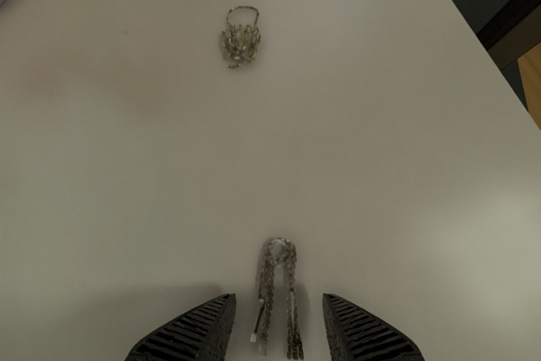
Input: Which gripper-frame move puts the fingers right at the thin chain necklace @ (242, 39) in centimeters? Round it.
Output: Left 2 cm; up 14 cm; forward 6 cm
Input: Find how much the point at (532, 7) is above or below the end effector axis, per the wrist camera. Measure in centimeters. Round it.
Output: Up 22 cm
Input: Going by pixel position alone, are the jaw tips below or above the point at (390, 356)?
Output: Above
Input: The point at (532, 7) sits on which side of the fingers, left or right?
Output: Right
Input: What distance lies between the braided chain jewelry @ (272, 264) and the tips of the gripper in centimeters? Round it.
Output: 2 cm
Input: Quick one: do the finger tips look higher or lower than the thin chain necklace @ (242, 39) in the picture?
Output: Lower
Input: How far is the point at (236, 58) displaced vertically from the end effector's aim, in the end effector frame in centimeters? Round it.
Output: Up 13 cm
